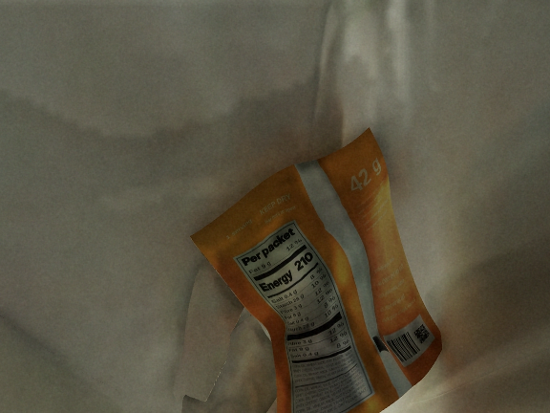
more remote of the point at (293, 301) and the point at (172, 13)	The point at (293, 301).
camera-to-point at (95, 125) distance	141 millimetres.
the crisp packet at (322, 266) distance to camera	154 millimetres.
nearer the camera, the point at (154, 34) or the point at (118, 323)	The point at (154, 34).
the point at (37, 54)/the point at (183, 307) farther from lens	The point at (183, 307).
